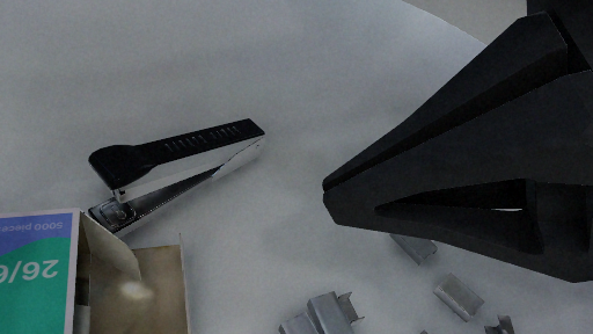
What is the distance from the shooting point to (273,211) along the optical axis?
23.3 cm

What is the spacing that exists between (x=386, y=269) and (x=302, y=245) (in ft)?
0.14

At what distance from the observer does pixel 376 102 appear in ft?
1.01

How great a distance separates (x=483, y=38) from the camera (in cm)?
150.2

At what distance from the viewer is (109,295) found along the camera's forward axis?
18.9cm

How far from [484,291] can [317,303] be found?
8.7 centimetres

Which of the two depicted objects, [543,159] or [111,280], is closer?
[543,159]

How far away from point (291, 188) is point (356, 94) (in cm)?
9.6

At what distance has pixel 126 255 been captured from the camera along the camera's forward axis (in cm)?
18.2

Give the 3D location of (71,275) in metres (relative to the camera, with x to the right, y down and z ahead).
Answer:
(-0.076, 0.036, 0.158)

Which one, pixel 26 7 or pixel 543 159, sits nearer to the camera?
pixel 543 159

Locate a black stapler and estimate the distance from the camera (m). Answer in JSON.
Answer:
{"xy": [146, 186], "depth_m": 0.202}

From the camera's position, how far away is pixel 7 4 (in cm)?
30.1

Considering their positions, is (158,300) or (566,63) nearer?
(566,63)

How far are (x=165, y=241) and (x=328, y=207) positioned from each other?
96 millimetres

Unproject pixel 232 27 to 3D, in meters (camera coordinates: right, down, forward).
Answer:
(-0.046, -0.099, 0.332)

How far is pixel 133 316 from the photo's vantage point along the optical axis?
0.18 meters

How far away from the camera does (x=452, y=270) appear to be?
231mm
